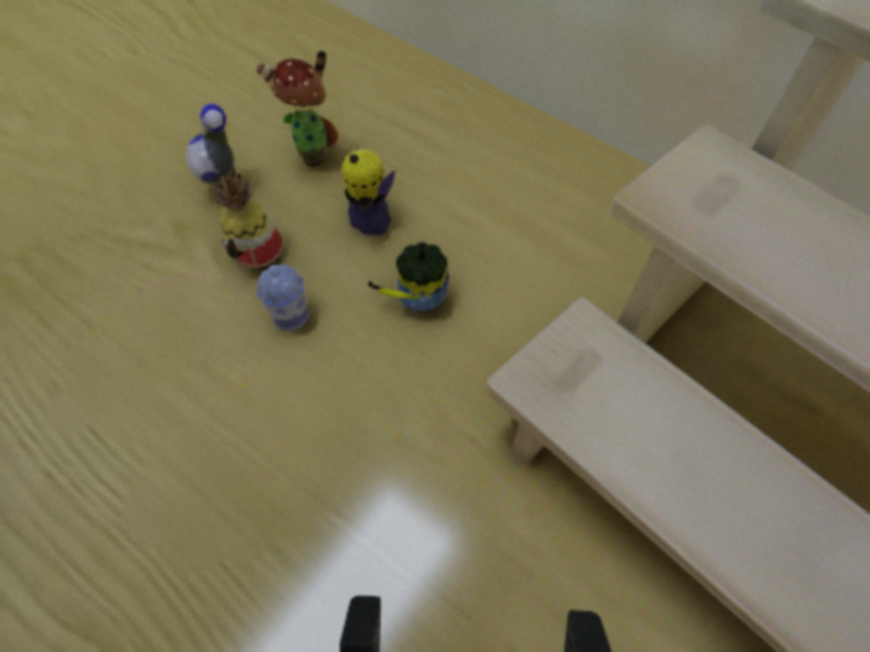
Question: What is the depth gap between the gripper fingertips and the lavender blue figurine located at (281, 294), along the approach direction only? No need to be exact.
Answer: 7in.

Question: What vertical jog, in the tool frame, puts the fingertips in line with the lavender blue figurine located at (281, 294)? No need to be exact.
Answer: Up: 2in.

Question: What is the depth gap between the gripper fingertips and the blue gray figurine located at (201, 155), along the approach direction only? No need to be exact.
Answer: 9in.

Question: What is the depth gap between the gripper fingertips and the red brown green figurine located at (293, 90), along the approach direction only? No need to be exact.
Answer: 9in.

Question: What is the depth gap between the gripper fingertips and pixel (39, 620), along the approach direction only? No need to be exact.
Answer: 3in.

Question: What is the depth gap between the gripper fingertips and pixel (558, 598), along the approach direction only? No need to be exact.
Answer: 4in.

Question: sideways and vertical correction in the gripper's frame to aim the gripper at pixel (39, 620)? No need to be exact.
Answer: Left: 7in and down: 3in.

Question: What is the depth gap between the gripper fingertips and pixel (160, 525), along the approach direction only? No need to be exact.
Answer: 5in.

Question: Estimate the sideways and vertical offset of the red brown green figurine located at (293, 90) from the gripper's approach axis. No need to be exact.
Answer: Left: 4in and up: 6in.

